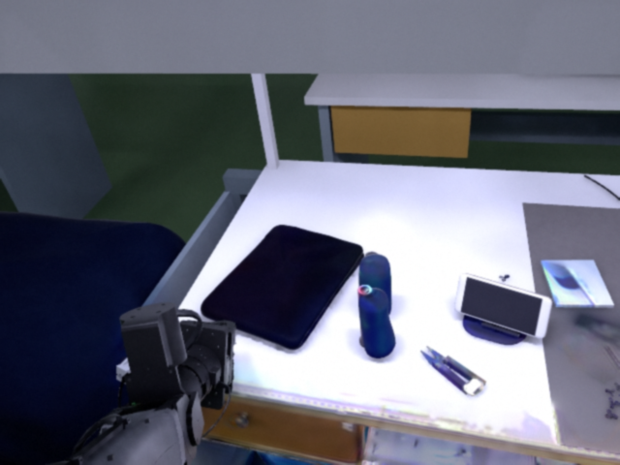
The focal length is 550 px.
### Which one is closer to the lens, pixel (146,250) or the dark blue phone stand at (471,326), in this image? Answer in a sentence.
Between pixel (146,250) and the dark blue phone stand at (471,326), the lens is nearest to the dark blue phone stand at (471,326).

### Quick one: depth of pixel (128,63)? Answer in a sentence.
Pixel (128,63) appears at a camera distance of 45.4 centimeters.

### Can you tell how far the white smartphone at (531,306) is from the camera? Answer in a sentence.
Along the camera's viewing axis, the white smartphone at (531,306) is 72.8 centimeters out.

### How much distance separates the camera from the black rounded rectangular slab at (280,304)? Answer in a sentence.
Measured from the camera, the black rounded rectangular slab at (280,304) is 81.7 centimeters away.

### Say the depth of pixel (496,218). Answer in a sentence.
Judging by eye, pixel (496,218) is 96.5 centimeters from the camera.

